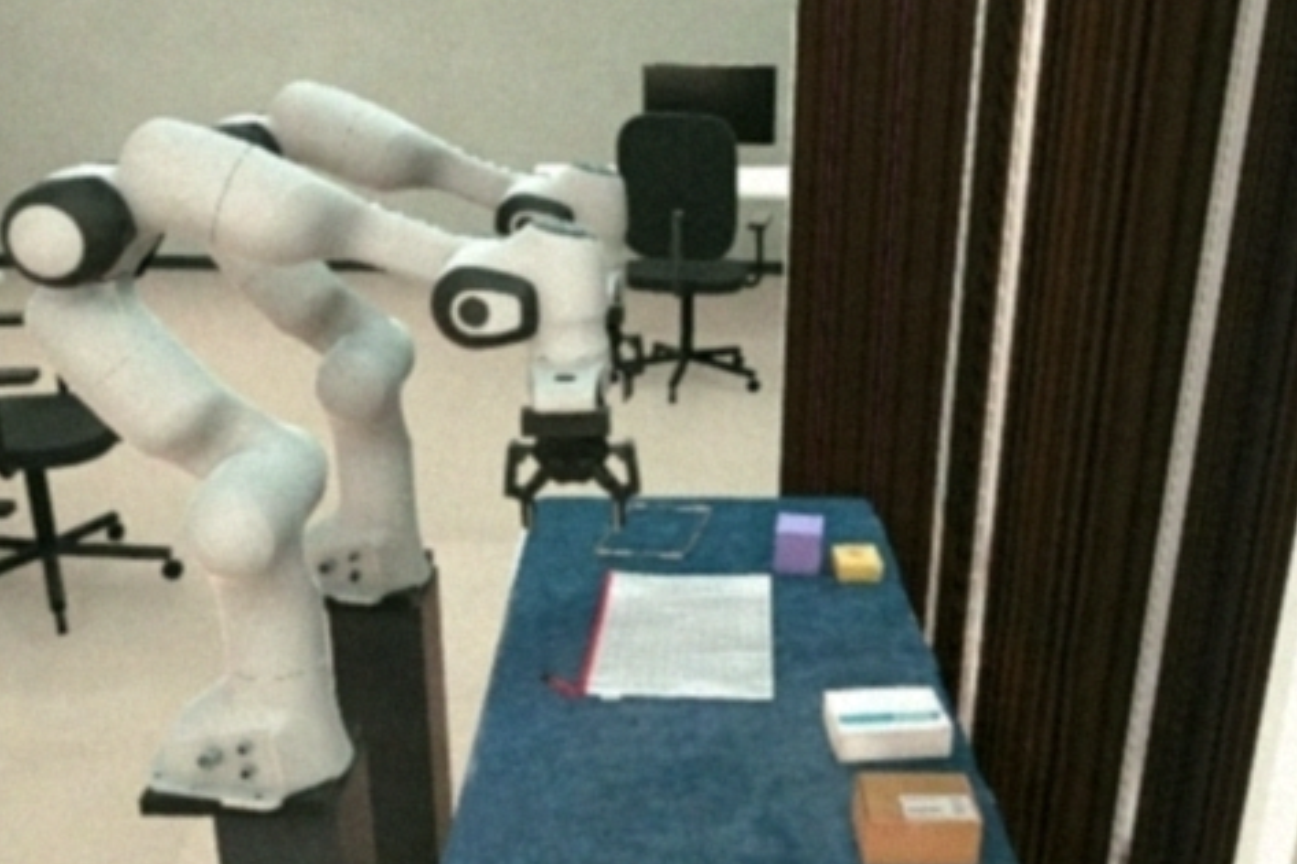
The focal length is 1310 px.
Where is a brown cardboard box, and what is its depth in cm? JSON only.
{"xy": [944, 840], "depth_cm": 137.2}
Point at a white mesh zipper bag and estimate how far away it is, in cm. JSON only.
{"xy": [653, 615], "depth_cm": 190.7}
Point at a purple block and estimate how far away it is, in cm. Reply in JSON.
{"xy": [807, 530], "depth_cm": 204.3}
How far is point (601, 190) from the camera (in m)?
1.76
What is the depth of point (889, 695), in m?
1.64
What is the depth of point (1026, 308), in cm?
158.8
